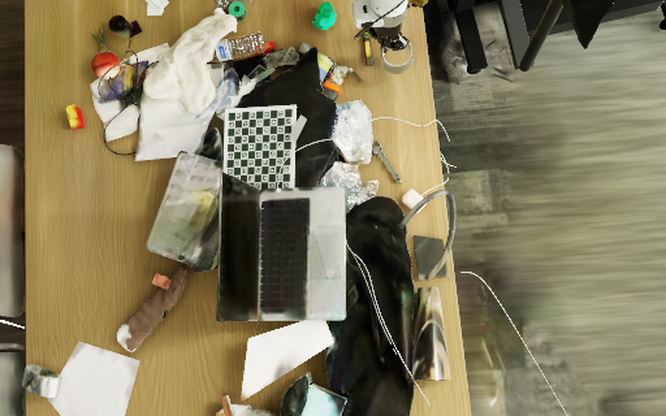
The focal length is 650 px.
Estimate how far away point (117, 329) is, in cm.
179.8
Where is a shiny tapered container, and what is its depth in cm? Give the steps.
Location: (429, 324)
Opposite edges: (431, 287), (431, 380)
Apparent size = 380 − 287 = 93 px
Physical size ≈ 23.6 cm
Depth = focal length × physical size / apparent size = 650 × 23.6 / 93 = 164.9 cm
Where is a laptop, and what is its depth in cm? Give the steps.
Location: (306, 248)
Opposite edges: (280, 188), (280, 321)
Apparent size = 321 − 188 = 133 px
Physical size ≈ 34.3 cm
Depth = focal length × physical size / apparent size = 650 × 34.3 / 133 = 167.6 cm
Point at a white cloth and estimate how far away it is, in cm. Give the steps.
Location: (176, 81)
Opposite edges: (175, 99), (207, 17)
Apparent size = √((207 − 175)² + (99 − 17)²) = 88 px
Physical size ≈ 27.0 cm
Depth = focal length × physical size / apparent size = 650 × 27.0 / 88 = 199.4 cm
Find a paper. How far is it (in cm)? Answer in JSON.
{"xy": [112, 109], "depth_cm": 191.6}
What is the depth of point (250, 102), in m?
1.764
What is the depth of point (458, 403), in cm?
168.0
